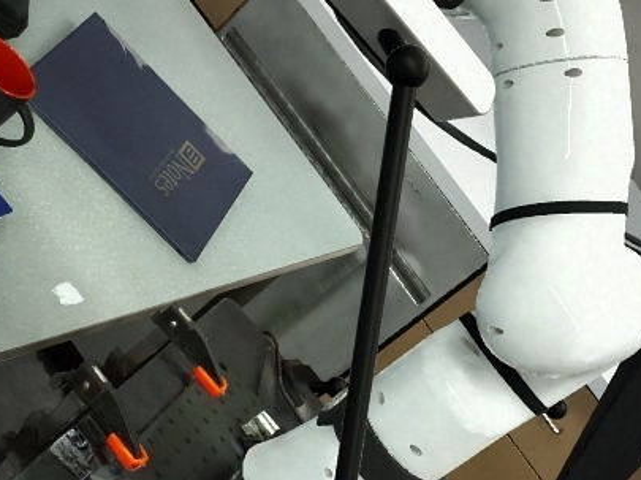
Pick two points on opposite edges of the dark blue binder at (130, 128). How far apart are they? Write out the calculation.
Real size ~ 29.1 cm
Opposite edges: (52, 49), (222, 220)
Size in the image = sqrt((222 - 52)**2 + (220 - 49)**2) = 241 px
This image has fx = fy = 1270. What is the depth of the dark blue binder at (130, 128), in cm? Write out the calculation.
Distance = focal length * real size / size in the image = 1270 * 29.1 / 241 = 153.3 cm
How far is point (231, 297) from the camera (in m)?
1.927
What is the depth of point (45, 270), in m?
1.273
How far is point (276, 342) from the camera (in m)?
1.488
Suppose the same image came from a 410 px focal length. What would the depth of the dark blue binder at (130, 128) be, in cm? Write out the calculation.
Distance = focal length * real size / size in the image = 410 * 29.1 / 241 = 49.5 cm
